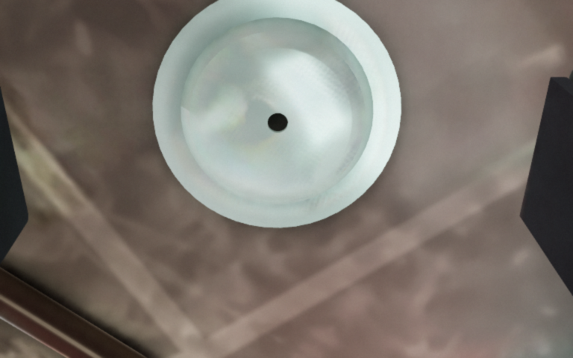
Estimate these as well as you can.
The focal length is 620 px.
[request] I'm wondering how far the pale round disc at x=202, y=125 is from the surface at x=223, y=84.
[reply] Approximately 0.4 inches.
[request] Give me the depth of the pale round disc at x=202, y=125.
[reply] About 4.8 inches from the camera.
[request] From the camera's point of view, is the surface at x=229, y=52 or the surface at x=1, y=199 farther away?
[reply] The surface at x=229, y=52 lies farther out.
